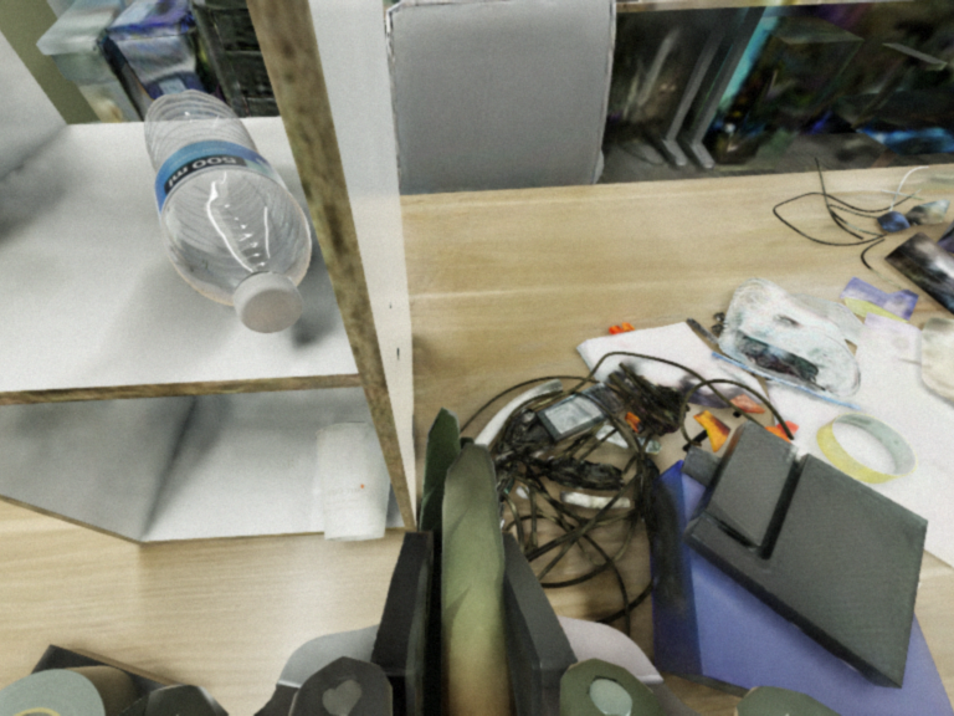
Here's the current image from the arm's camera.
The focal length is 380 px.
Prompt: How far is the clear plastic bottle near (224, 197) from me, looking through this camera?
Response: It's 16.0 centimetres away.

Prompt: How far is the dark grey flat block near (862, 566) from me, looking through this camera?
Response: It's 31.4 centimetres away.

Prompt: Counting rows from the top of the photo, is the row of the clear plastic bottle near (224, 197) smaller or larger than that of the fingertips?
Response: The row number is smaller for the clear plastic bottle near (224, 197).

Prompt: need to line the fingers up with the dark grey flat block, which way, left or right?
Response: Pretty sure it's right.

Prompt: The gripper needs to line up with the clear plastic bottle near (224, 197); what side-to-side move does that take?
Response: For the clear plastic bottle near (224, 197): 9.3 centimetres left.

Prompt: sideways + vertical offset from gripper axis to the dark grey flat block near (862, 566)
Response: To center the dark grey flat block near (862, 566) on the tool axis, the gripper moves 35.0 centimetres right and 13.7 centimetres down.

